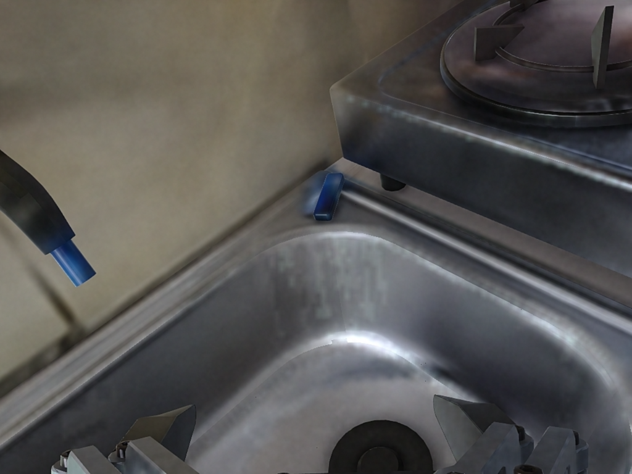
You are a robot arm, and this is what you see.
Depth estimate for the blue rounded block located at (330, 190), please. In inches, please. It's 23 inches away.
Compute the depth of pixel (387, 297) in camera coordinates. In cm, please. 57 centimetres, roughly.
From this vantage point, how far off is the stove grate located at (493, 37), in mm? It's about 469 millimetres away.
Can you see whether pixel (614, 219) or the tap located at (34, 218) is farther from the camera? Pixel (614, 219) is deeper.
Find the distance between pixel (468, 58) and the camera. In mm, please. Close to 492 millimetres.
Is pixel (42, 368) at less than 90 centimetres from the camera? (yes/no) yes
